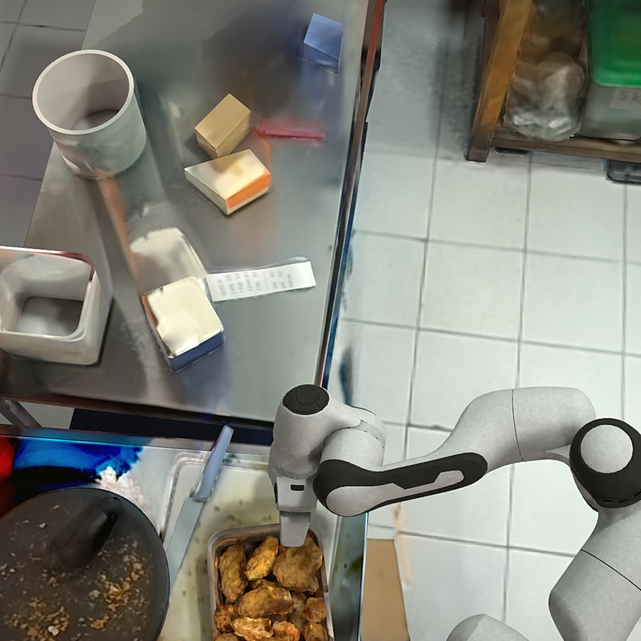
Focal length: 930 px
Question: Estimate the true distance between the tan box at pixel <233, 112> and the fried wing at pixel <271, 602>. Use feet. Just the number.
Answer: 3.3

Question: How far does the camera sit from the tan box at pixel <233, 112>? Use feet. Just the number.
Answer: 6.5

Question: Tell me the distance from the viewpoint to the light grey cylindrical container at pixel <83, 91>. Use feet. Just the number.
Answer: 6.6

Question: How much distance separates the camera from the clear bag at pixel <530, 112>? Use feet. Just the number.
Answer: 9.1

